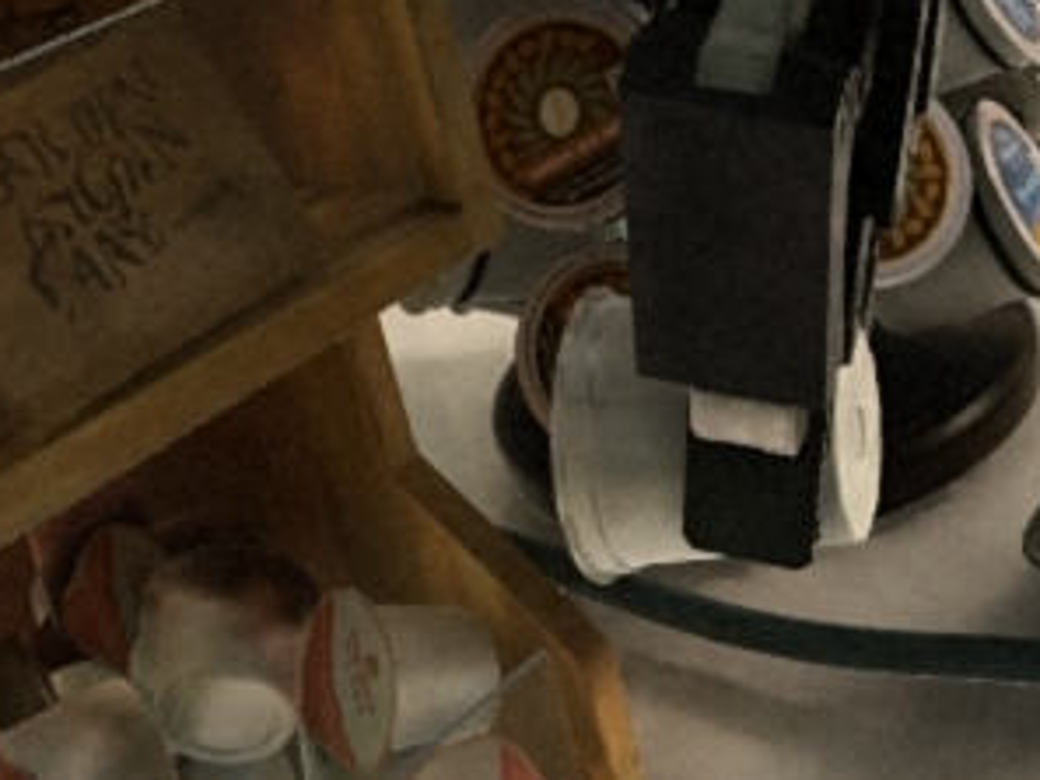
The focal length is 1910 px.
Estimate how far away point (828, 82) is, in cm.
22.0
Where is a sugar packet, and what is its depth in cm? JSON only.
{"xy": [43, 330], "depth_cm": 25.7}
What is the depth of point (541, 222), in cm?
40.8
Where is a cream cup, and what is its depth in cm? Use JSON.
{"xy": [446, 662], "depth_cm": 34.3}
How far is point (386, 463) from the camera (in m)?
0.356
